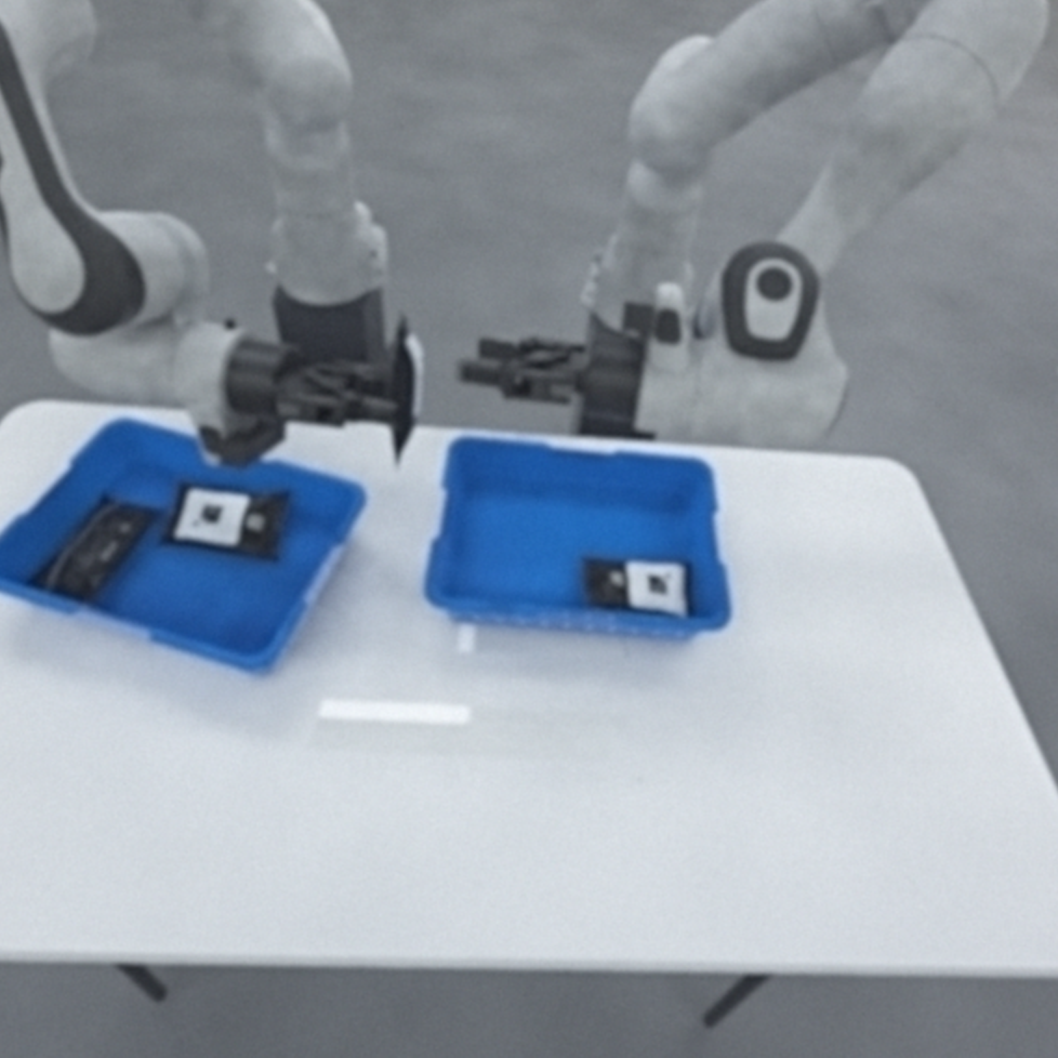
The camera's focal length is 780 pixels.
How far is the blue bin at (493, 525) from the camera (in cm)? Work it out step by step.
Physical span: about 31.8 cm
Opposite edges: (439, 527), (719, 550)
Apparent span = sqrt((719 - 439)^2 + (550 - 527)^2) = 281 px
Distance = focal length * physical span / apparent span = 780 * 31.8 / 281 = 88.3 cm
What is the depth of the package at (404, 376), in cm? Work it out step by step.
Physical span: about 12.1 cm
Opposite edges: (404, 317), (404, 449)
Apparent span = 449 - 317 = 132 px
Distance = focal length * physical span / apparent span = 780 * 12.1 / 132 = 71.5 cm
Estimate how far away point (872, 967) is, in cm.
69.0
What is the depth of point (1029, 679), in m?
1.85
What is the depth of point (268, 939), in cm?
65.1
